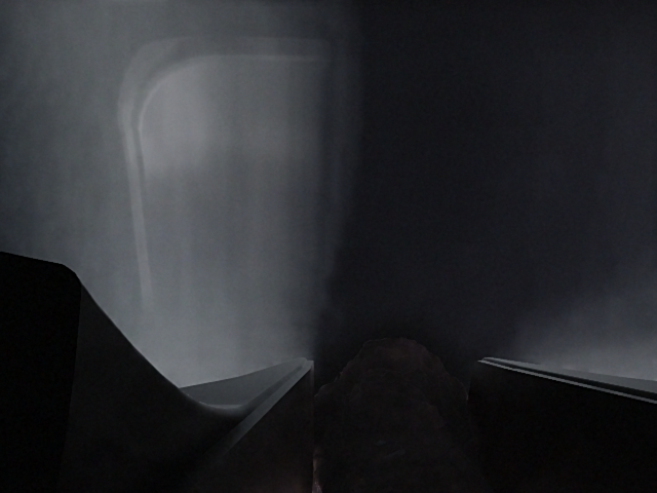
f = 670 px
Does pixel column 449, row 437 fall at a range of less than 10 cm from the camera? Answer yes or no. yes
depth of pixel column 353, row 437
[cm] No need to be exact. 9 cm
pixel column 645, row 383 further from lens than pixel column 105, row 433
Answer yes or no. yes
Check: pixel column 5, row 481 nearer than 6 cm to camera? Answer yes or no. yes
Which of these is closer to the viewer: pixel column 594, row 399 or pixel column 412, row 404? pixel column 594, row 399
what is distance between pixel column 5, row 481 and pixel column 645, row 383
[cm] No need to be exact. 5 cm
